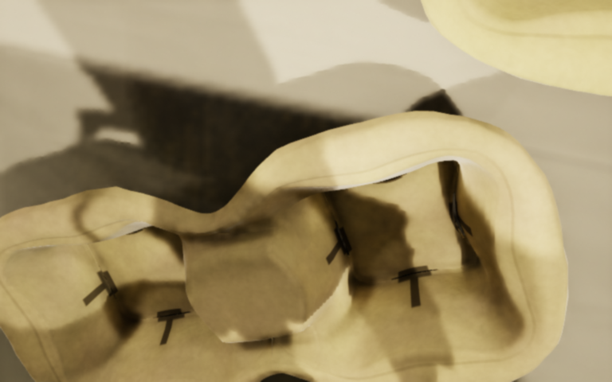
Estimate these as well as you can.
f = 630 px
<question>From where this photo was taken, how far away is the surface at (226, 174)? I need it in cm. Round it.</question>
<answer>The surface at (226, 174) is at a depth of 26 cm.</answer>
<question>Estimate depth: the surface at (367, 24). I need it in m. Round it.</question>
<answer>From the viewpoint of this photo, the surface at (367, 24) is 0.22 m away.</answer>
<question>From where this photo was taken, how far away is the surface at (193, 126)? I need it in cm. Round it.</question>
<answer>From where the picture was taken, the surface at (193, 126) is about 25 cm away.</answer>
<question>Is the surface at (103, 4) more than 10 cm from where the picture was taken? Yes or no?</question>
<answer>yes</answer>
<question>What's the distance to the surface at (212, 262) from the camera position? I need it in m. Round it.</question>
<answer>The z-distance from the camera to the surface at (212, 262) is 0.23 m.</answer>
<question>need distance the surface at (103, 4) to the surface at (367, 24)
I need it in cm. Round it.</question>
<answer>The distance from the surface at (103, 4) to the surface at (367, 24) is 10 cm.</answer>
